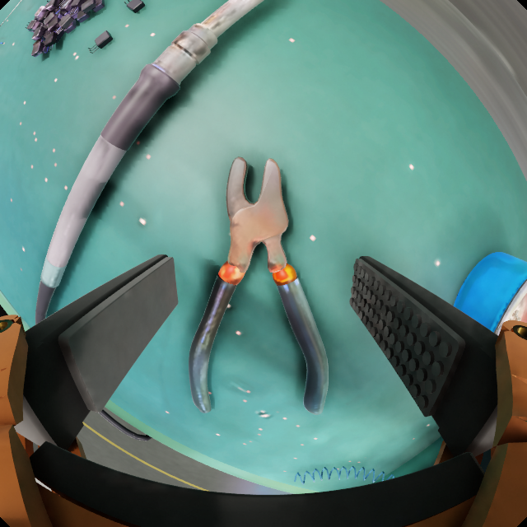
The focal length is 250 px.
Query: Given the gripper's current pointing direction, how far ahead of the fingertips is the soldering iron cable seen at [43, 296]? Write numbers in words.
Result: five millimetres
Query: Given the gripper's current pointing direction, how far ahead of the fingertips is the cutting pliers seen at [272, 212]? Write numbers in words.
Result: eight millimetres
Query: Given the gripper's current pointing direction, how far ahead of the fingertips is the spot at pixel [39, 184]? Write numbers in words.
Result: nineteen millimetres
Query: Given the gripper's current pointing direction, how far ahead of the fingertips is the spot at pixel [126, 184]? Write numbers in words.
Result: nineteen millimetres
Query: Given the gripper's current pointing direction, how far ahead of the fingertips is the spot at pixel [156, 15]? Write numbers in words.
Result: twenty millimetres
